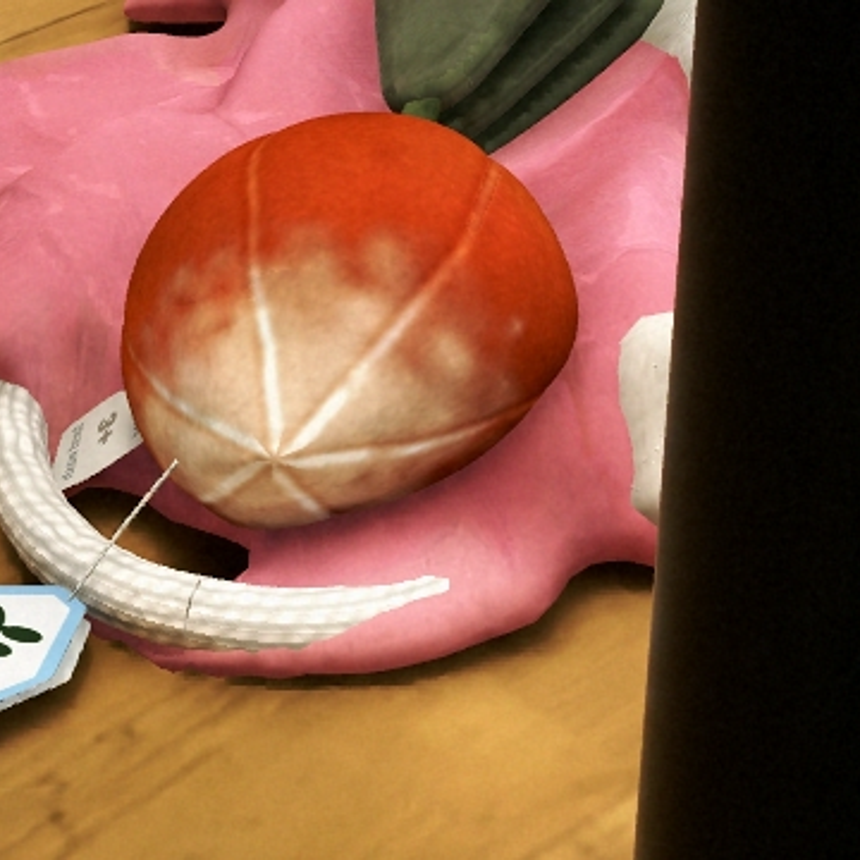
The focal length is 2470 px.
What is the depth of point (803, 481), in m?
0.163
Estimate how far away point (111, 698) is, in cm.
42.5
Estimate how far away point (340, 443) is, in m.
0.418
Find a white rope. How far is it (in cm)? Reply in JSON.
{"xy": [249, 627], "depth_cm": 42.2}
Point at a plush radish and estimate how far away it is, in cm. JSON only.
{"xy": [349, 352], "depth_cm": 41.4}
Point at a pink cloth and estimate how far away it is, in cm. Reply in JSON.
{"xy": [619, 192], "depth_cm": 46.4}
